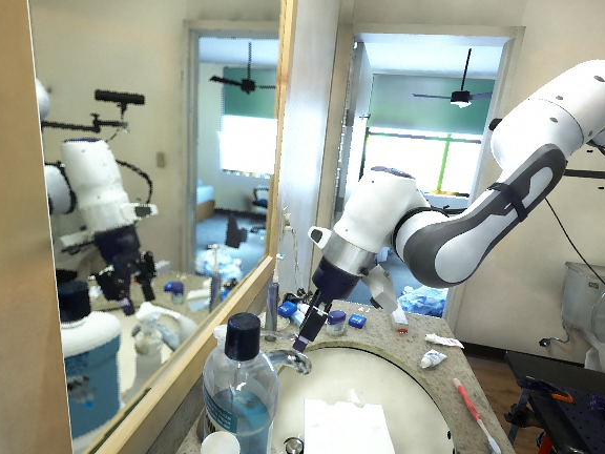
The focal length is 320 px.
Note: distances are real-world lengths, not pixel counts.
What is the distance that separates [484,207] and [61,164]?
18.79 inches

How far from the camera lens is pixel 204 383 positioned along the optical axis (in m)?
0.376

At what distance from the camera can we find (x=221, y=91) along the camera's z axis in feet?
1.674

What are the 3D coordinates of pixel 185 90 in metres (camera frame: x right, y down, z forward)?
(-0.153, -0.177, 0.408)

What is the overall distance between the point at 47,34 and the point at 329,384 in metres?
0.843

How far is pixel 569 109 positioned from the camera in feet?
1.518

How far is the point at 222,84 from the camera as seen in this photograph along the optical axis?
51.1 centimetres

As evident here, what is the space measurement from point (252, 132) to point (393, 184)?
350mm

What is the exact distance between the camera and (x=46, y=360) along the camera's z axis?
9.31 inches

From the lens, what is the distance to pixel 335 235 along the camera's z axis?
1.725 feet

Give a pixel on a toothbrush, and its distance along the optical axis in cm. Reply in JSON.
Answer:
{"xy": [491, 445], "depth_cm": 55.5}

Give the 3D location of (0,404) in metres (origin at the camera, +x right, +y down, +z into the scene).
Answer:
(-0.203, 0.119, 0.206)

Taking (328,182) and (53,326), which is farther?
(328,182)

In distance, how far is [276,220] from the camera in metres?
0.965

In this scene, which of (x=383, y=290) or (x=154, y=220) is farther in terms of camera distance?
(x=383, y=290)

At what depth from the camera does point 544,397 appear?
2.529 feet

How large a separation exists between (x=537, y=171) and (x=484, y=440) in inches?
18.64
